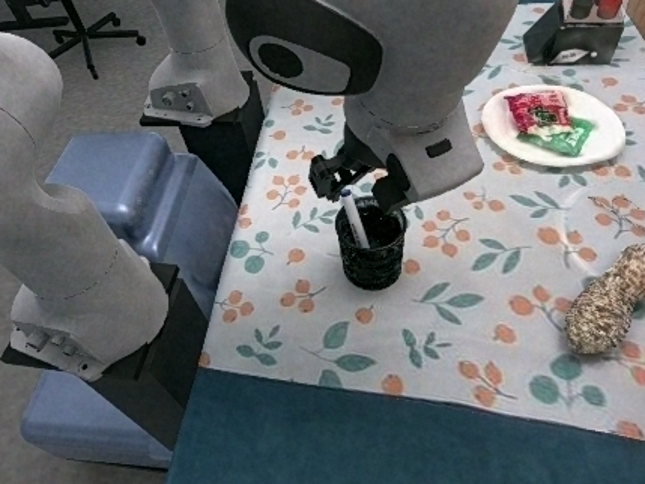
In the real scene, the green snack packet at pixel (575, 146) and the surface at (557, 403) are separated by 0.418 m, point to point.
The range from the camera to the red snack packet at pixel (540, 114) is 0.804 m.
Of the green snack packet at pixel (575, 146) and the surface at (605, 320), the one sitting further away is the green snack packet at pixel (575, 146).
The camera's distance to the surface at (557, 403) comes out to 0.564 m.
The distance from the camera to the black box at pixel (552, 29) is 0.878 m.
